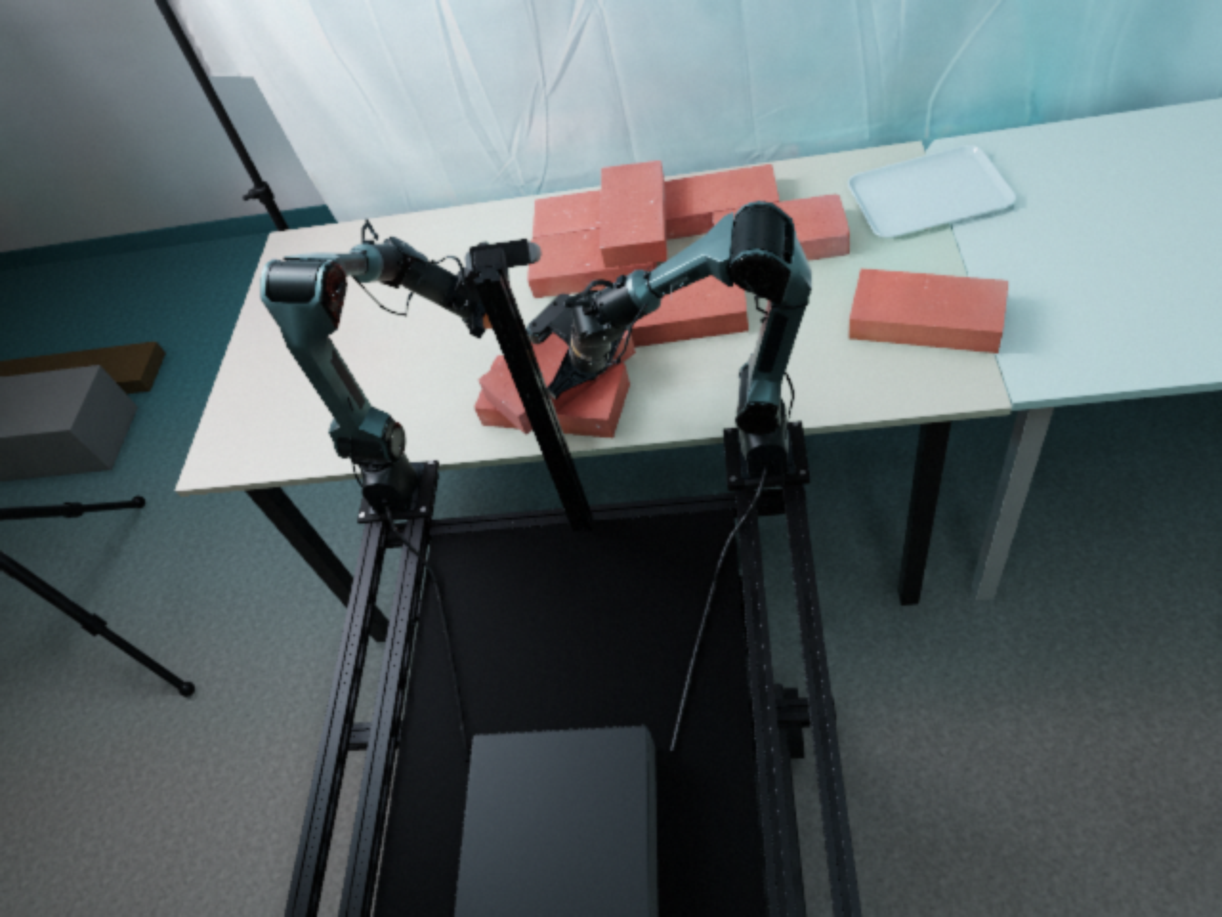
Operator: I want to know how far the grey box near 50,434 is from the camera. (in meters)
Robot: 2.63 m.
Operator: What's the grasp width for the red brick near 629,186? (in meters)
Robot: 0.12 m.
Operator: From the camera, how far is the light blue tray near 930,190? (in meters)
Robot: 1.74 m.
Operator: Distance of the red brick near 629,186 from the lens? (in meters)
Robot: 1.75 m.
